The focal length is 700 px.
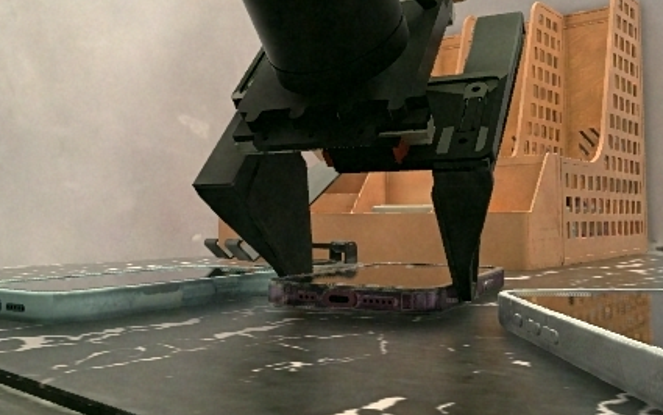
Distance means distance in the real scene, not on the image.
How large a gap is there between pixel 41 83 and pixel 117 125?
3.72 inches

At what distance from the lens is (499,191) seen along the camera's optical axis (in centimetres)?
59.9

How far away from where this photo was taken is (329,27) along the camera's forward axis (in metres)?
0.249

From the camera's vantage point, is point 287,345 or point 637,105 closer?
point 287,345

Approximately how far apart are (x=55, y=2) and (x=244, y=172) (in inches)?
20.85

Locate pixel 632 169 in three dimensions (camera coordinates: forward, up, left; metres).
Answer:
(0.743, 0.040, -0.310)

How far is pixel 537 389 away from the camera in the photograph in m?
0.167

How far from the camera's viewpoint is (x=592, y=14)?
2.644 feet

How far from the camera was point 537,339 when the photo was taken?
214 mm

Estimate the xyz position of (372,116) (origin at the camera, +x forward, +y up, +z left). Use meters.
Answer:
(0.258, 0.034, -0.015)

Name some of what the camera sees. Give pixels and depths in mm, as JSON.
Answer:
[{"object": "phone", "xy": [336, 292], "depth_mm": 280}]

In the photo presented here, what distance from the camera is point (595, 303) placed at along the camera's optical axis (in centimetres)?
23.2

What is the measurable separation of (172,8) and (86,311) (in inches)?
24.89

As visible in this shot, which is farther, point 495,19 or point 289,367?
point 495,19

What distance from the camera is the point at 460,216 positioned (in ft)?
0.857

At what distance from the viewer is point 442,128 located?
261mm

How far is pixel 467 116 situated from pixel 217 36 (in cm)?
66.9
